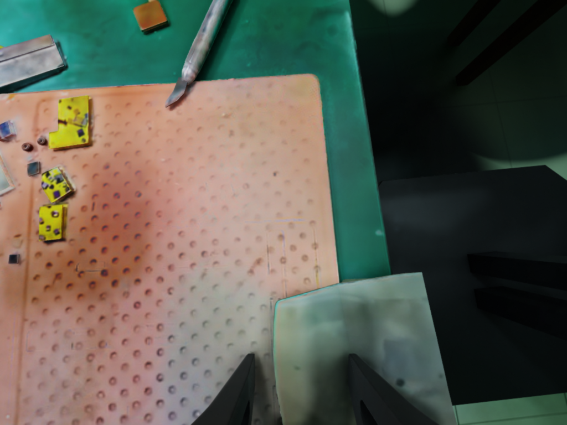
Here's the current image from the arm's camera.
Seen from the camera, the silver rectangular block near 38,56 lies at a depth of 10.8 cm.
Of the spot at pixel 502,201 and the spot at pixel 187,381, the one farther from the camera is the spot at pixel 502,201.
Looking through the camera, the small electronic component near 9,134 is about 10.1 cm away.
